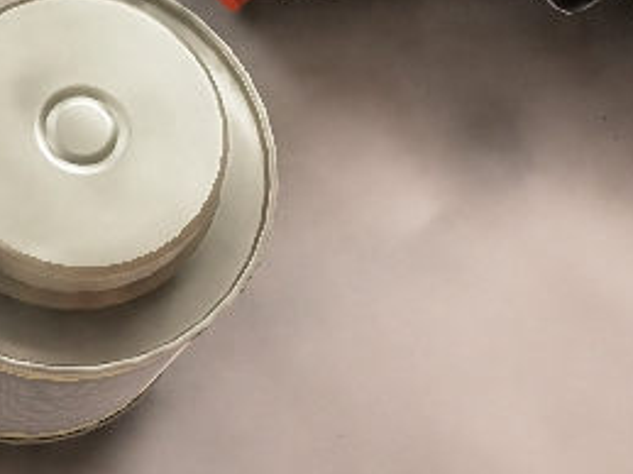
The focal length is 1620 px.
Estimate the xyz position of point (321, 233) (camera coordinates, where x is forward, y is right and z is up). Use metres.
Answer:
(0.344, 0.001, 0.001)

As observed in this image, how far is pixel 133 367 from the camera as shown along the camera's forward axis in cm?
24.7

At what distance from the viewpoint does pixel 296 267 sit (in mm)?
341

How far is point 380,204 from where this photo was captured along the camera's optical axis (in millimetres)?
349

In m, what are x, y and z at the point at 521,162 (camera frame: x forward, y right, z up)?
(0.360, 0.046, 0.017)

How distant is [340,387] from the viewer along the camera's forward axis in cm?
33.7

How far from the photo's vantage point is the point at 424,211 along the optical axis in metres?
0.352

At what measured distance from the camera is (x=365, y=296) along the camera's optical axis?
1.126 feet

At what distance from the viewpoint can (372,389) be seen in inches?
13.33

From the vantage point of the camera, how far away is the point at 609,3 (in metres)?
0.376

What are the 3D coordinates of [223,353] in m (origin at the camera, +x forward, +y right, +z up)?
(0.333, -0.019, -0.024)

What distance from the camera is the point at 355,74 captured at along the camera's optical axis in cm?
35.5
